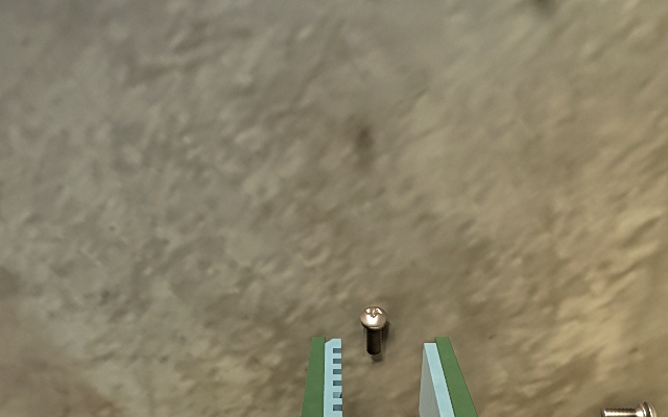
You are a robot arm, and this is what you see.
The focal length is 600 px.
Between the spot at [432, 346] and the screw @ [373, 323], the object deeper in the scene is the screw @ [373, 323].
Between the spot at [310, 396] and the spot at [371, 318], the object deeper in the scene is the spot at [371, 318].
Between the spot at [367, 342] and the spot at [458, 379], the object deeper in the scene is the spot at [367, 342].
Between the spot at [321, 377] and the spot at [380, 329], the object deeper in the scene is the spot at [380, 329].
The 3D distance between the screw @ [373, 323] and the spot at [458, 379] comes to 4 centimetres.
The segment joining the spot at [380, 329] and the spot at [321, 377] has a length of 5 centimetres.
